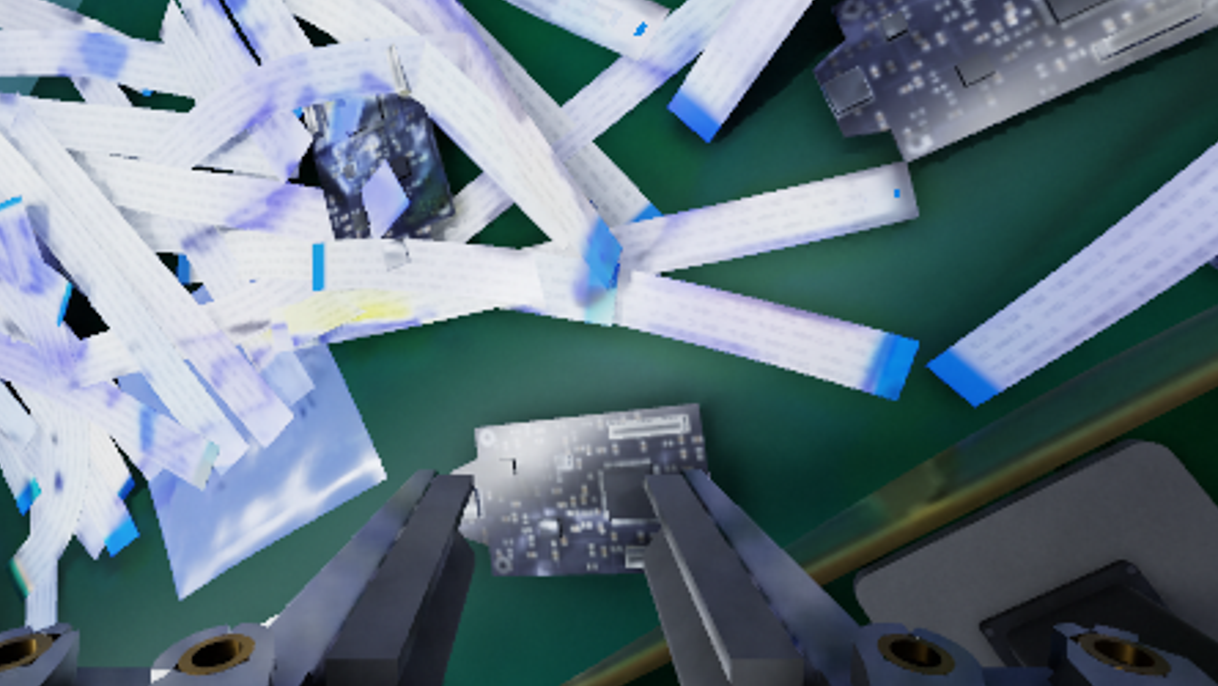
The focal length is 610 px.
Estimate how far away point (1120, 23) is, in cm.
12.5
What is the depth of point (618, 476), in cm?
15.6
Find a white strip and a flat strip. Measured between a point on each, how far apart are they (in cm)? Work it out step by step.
White strip: at (802, 338), depth: about 15.1 cm
Flat strip: at (739, 234), depth: about 15.6 cm
Gap in the image plane: about 3.0 cm
Depth gap = 15.6 - 15.1 = 0.5 cm
Distance = sqrt(gap in the image plane^2 + depth gap^2) = sqrt(3.0^2 + 0.5^2) = 3.0 cm
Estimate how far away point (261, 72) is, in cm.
18.9
